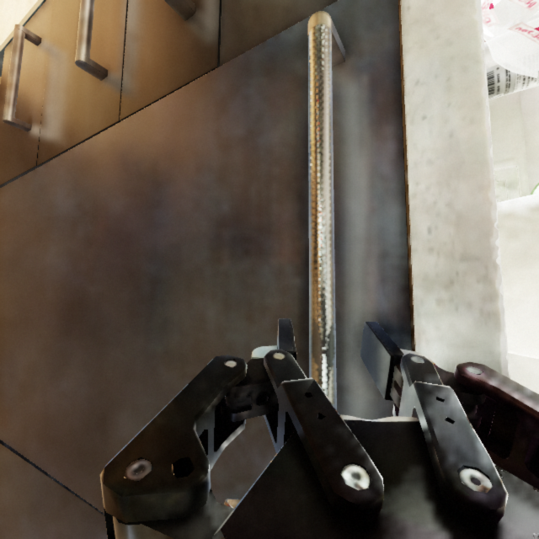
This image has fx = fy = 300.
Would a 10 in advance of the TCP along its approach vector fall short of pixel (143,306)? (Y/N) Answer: N
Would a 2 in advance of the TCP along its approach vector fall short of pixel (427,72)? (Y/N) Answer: N
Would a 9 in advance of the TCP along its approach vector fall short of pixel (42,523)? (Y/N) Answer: N
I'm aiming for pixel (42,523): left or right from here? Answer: Left, judging by the image.
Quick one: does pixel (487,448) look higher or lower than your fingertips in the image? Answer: Pixel (487,448) is lower in the image.
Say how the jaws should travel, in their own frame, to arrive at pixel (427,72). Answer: You'd move 5.3 cm to the right, 13.8 cm up and 2.9 cm forward.
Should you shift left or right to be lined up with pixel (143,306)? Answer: Confirmed: left.
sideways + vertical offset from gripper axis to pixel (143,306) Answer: The alignment correction needed for pixel (143,306) in the gripper frame is 15.3 cm to the left and 3.1 cm down.
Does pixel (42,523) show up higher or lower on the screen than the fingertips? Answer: In the 2D image, pixel (42,523) appears lower than the fingertips.
